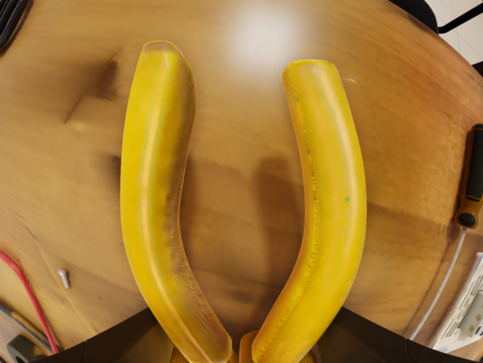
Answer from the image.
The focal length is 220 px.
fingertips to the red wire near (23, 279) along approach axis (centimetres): 1.3
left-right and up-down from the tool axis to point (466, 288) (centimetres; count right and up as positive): [14.8, -2.6]
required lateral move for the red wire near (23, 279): left
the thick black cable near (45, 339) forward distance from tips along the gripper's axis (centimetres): 1.2
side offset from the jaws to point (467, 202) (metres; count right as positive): 0.115
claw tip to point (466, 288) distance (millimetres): 151
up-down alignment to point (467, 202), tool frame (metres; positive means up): 0.034
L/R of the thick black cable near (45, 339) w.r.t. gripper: left
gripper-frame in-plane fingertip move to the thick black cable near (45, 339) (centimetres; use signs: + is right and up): [-13.9, -6.9]
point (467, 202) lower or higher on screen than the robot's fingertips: higher
